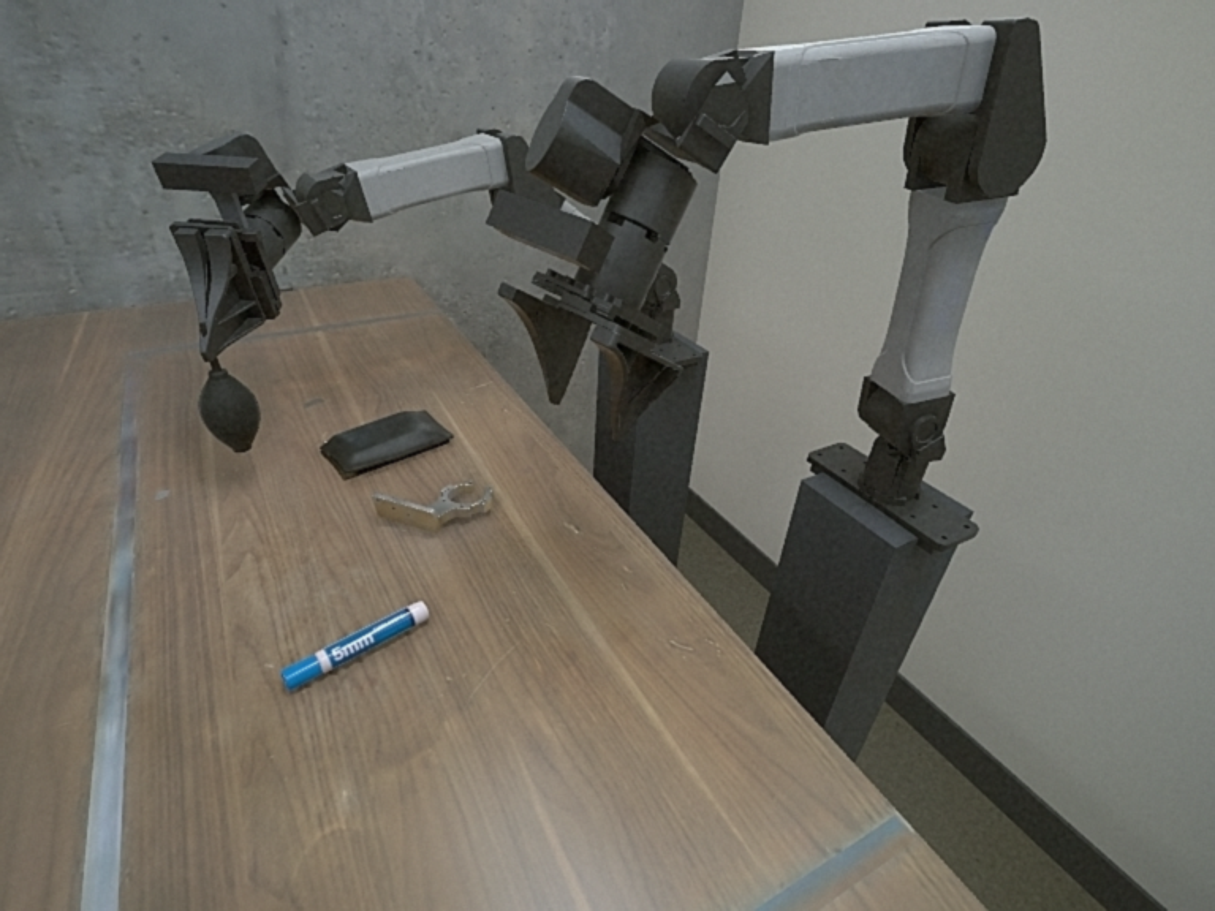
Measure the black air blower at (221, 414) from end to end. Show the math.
Actual size ≈ 5.7 cm
Endpoints: (207, 429), (248, 388)
Apparent size = √((248 - 207)² + (429 - 388)²) = 58 px
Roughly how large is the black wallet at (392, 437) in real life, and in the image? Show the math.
Actual size ≈ 14.0 cm
Endpoints: (328, 461), (438, 422)
Apparent size = √((438 - 328)² + (461 - 422)²) = 117 px
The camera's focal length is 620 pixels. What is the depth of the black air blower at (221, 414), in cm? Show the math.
Depth = focal length · actual size / apparent size = 620 · 5.7 / 58 = 60.9 cm
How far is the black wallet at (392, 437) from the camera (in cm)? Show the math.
Depth = focal length · actual size / apparent size = 620 · 14.0 / 117 = 74.2 cm
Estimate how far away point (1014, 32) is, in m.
0.440
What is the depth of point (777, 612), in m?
0.870
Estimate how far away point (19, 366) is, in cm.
90.6
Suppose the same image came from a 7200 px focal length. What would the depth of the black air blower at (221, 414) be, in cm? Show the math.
Depth = focal length · actual size / apparent size = 7200 · 5.7 / 58 = 707.6 cm
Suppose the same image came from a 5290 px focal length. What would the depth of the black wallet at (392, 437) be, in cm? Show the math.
Depth = focal length · actual size / apparent size = 5290 · 14.0 / 117 = 633.0 cm
